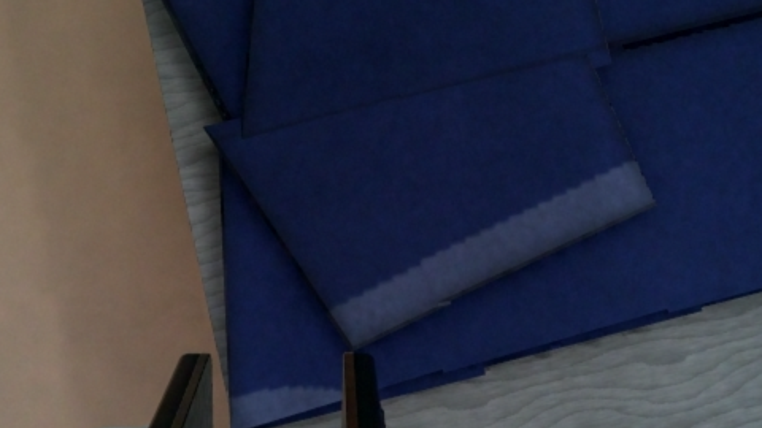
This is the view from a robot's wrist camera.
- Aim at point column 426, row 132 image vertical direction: up
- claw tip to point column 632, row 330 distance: 0.136 meters
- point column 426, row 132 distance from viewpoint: 0.246 meters
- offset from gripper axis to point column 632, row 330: 0.107 meters right, 0.018 meters down
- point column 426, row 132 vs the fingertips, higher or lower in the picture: higher
